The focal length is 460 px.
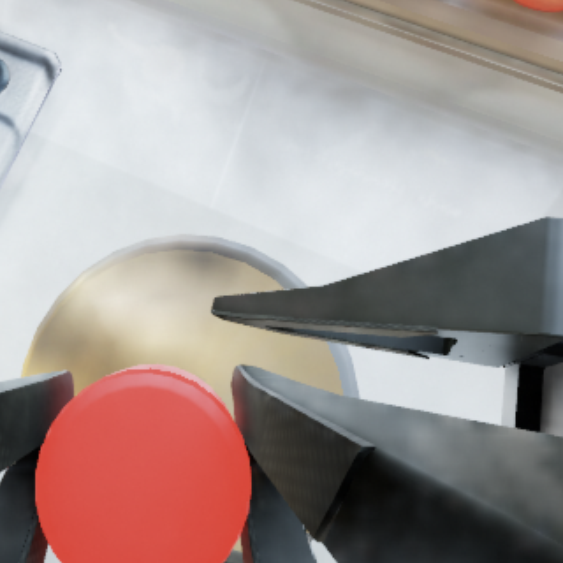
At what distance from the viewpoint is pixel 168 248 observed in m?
0.16

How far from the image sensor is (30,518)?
6.3cm

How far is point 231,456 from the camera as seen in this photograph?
2.70 inches

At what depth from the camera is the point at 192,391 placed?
2.71 inches

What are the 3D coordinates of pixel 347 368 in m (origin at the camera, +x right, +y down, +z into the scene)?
(0.021, 0.031, 0.180)

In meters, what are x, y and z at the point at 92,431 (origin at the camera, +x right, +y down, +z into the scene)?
(-0.028, 0.022, 0.065)

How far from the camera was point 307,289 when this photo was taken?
112 millimetres

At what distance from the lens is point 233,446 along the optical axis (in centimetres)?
6.9

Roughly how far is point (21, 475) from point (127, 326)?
6.9 cm

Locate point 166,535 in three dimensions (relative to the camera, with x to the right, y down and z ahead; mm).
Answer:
(-17, 36, 65)

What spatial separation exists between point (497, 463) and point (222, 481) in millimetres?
48

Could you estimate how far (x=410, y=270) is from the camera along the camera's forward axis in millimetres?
100

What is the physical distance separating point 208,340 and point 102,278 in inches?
1.94

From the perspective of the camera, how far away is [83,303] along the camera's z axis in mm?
147

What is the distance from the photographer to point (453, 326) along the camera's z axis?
0.304 feet
